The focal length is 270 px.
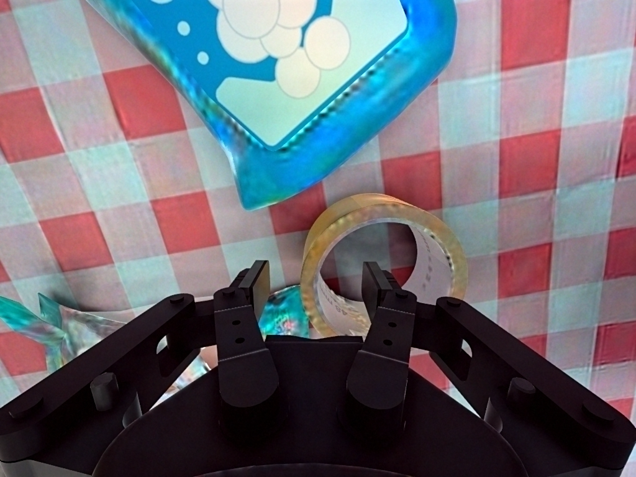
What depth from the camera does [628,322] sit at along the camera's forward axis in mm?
217

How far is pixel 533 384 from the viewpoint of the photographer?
6.6 centimetres

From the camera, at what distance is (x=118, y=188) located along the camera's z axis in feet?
0.60

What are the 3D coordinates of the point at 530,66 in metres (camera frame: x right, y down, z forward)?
(0.132, -0.107, 0.167)

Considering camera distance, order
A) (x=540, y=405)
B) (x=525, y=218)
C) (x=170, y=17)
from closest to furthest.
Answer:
(x=540, y=405) < (x=170, y=17) < (x=525, y=218)

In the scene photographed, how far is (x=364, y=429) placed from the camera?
5.3 centimetres

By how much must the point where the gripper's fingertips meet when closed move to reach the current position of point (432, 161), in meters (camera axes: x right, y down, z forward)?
(0.079, -0.075, 0.030)

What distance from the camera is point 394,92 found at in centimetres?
12.9

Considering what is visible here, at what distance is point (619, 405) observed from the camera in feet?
0.79

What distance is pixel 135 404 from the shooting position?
70mm

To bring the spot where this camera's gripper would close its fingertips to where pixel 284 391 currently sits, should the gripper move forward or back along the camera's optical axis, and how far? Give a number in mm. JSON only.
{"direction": "back", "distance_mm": 88}

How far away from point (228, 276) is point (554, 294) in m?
0.25

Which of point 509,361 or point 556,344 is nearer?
point 509,361

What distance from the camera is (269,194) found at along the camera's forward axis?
145 mm

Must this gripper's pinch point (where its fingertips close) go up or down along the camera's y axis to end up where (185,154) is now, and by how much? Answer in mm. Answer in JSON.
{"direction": "up", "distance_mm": 79}

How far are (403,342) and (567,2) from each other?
225mm

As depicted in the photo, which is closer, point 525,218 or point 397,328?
point 397,328

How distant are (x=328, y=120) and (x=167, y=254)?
0.494 ft

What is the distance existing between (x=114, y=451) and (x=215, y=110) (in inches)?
5.11

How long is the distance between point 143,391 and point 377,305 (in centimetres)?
9.0

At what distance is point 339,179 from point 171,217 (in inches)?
4.78

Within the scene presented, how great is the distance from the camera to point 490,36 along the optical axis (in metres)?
0.16

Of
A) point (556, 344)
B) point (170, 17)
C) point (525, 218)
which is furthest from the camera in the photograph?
point (556, 344)

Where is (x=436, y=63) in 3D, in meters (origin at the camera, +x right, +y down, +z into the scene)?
(0.057, -0.084, 0.128)

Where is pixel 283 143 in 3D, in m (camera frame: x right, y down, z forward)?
(-0.017, -0.047, 0.134)

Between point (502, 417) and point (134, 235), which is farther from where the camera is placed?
point (134, 235)

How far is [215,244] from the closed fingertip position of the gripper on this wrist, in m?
0.09
